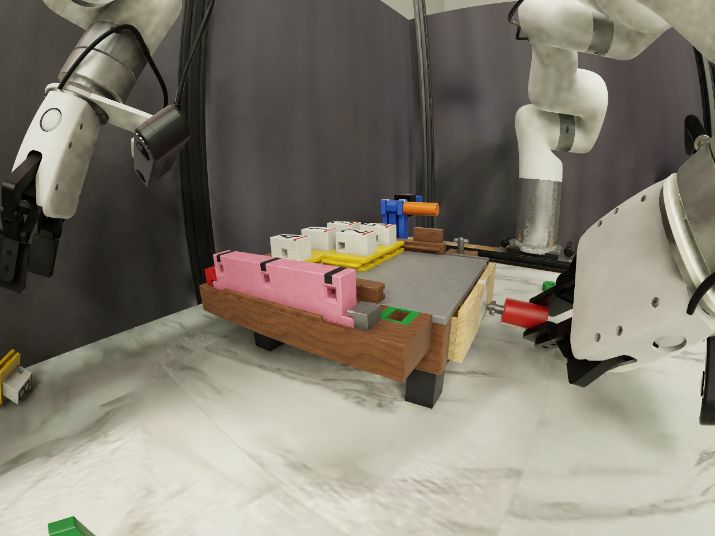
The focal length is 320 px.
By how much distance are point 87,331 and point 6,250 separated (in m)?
0.246

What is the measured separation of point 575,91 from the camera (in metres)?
0.405

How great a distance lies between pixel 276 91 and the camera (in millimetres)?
522

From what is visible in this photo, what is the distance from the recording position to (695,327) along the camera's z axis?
87 mm

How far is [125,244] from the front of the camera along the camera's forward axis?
1.203ft

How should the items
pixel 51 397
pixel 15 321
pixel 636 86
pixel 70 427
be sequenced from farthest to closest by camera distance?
pixel 636 86
pixel 15 321
pixel 51 397
pixel 70 427

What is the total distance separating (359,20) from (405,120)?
0.335 meters

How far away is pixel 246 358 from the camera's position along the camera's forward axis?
12.18 inches

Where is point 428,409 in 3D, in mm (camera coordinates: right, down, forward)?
(56, 111, 230)

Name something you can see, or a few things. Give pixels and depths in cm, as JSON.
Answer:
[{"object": "box", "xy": [384, 320], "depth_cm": 20.3}, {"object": "pink bar", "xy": [326, 281], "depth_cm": 19.6}, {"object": "tile", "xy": [349, 252], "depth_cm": 32.5}, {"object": "knob", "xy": [511, 312], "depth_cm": 24.7}]

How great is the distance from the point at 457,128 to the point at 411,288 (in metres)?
0.771

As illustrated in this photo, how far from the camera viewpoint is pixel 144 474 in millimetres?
151

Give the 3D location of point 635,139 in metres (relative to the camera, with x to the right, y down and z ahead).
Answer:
(0.703, -0.325, 0.541)

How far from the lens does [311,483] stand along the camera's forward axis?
165mm

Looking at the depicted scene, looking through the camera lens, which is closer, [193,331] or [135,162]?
[135,162]

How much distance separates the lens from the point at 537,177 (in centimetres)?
55.0

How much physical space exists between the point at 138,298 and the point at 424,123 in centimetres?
84.7

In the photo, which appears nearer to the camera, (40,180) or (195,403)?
(40,180)
